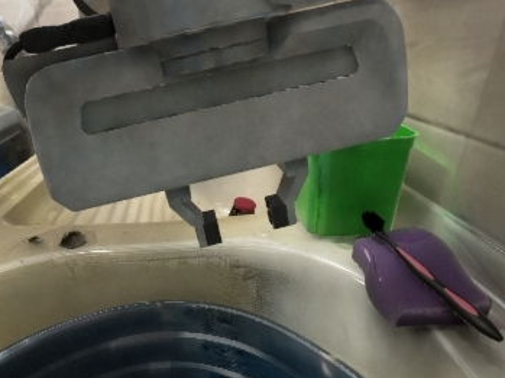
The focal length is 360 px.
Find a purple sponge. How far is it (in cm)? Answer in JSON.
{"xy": [397, 287], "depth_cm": 30.5}
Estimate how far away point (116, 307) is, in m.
0.356
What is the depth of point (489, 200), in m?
0.329
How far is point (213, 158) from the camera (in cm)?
19.1
